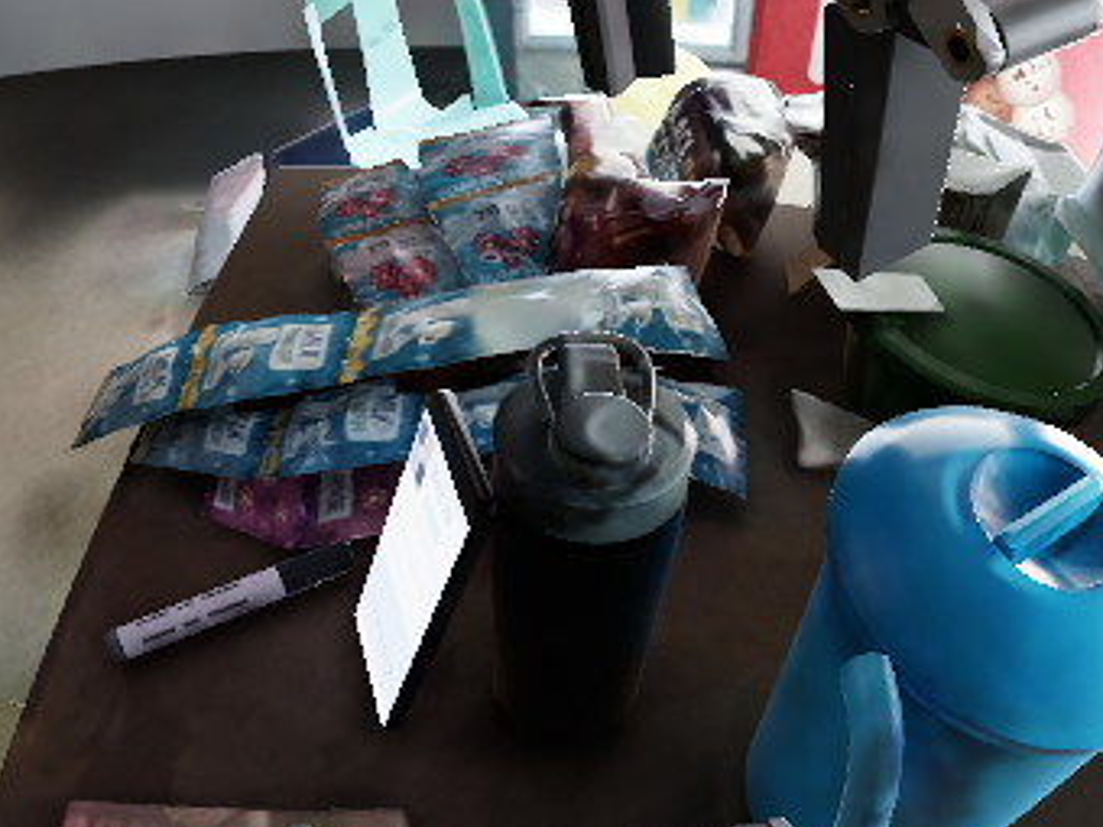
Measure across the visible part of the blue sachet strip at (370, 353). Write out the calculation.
Actual size ≈ 38.0 cm
Edges: (97, 391), (703, 307)
Size in pixels = √((703 − 97)² + (391 − 307)²) = 612 px
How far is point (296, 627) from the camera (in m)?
0.463
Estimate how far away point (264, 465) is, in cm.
50.1
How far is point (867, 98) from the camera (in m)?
0.135
